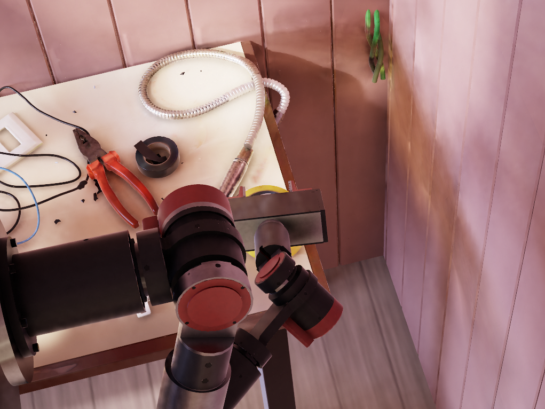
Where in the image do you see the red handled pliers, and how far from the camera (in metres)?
[94,167], 1.966 metres

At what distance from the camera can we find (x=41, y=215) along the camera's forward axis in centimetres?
195.1

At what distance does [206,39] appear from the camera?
2084 mm

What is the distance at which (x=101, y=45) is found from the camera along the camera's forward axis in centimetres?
203.6

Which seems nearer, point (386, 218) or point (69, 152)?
point (69, 152)

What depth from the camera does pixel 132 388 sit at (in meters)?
2.659

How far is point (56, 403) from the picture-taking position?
8.700 feet

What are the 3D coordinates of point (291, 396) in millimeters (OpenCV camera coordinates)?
(31, 324, 2218)

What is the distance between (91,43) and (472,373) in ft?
2.678

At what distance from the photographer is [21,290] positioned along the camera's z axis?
123.2cm

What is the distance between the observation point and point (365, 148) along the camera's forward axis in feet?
8.019

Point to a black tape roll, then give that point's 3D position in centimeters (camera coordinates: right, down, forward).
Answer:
(155, 145), at (-17.7, -8.9, 199.0)

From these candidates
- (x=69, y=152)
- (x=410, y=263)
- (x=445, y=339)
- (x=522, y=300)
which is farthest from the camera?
(x=410, y=263)

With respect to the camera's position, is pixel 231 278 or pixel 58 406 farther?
pixel 58 406

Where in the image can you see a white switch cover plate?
[15, 127]

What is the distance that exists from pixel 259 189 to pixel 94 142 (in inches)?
11.05

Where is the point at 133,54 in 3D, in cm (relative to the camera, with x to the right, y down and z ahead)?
(-21.8, -23.7, 207.1)

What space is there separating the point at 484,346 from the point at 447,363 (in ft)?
1.138

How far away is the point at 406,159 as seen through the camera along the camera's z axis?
2290 millimetres

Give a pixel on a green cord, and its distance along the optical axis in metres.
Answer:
(378, 68), 2.199 metres

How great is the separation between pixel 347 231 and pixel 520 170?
3.587 feet

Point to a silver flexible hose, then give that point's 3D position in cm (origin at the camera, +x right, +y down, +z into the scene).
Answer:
[146, 77], at (-19.8, -20.0, 206.6)
